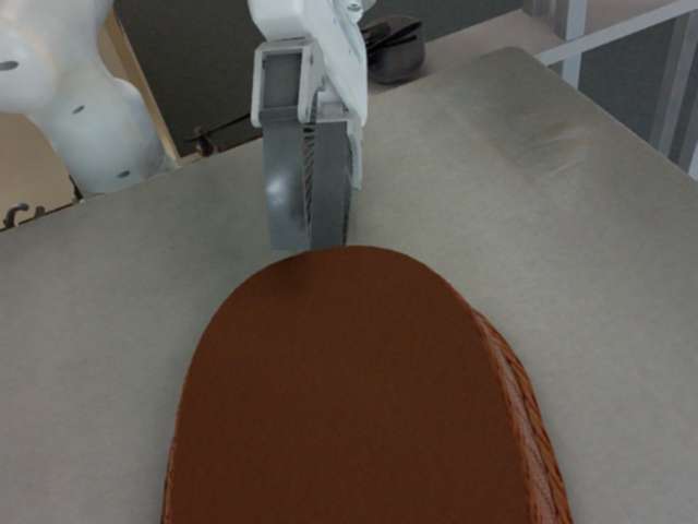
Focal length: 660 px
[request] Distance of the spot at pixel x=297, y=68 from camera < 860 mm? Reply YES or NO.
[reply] YES.
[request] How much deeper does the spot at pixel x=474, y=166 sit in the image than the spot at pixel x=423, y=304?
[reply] The range offset of the spot at pixel x=474, y=166 beyond the spot at pixel x=423, y=304 is 178 mm.
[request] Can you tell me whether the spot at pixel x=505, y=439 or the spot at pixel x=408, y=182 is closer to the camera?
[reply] In this photo, of the spot at pixel x=505, y=439 and the spot at pixel x=408, y=182, the one closer to the camera is the spot at pixel x=505, y=439.
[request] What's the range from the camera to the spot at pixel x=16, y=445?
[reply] The camera depth at the spot at pixel x=16, y=445 is 468 mm.
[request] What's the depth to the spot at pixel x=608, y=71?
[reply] The spot at pixel x=608, y=71 lies at roughly 1957 mm from the camera.
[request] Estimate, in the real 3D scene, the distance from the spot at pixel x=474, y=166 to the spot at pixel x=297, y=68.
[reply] Going straight from the spot at pixel x=474, y=166 to the spot at pixel x=297, y=68 covers 230 mm.
